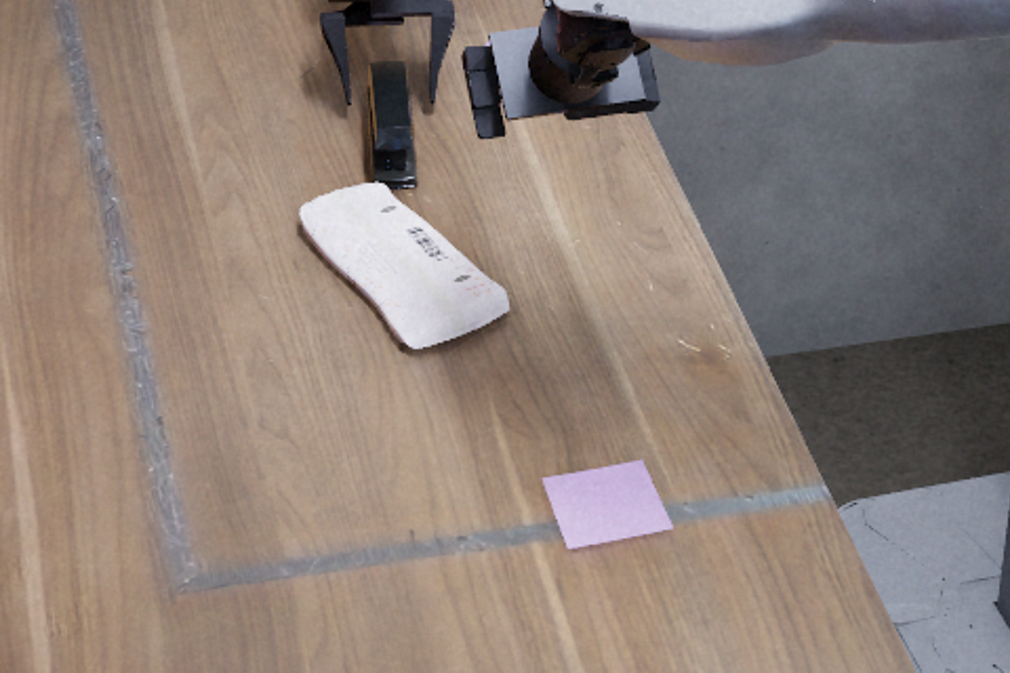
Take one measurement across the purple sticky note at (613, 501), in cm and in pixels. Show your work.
Physical size ≈ 7.5 cm
Opposite edges: (555, 513), (656, 493)
Size in the image = sqrt((656 - 555)^2 + (513 - 493)^2) = 103 px
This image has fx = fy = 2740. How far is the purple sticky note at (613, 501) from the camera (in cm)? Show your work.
Distance from the camera = focal length * physical size / size in the image = 2740 * 7.5 / 103 = 199.5 cm
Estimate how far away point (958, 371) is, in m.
3.54
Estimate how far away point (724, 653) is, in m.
1.83
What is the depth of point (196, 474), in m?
1.97
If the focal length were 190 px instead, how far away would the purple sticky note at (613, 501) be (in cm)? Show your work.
Distance from the camera = focal length * physical size / size in the image = 190 * 7.5 / 103 = 13.8 cm
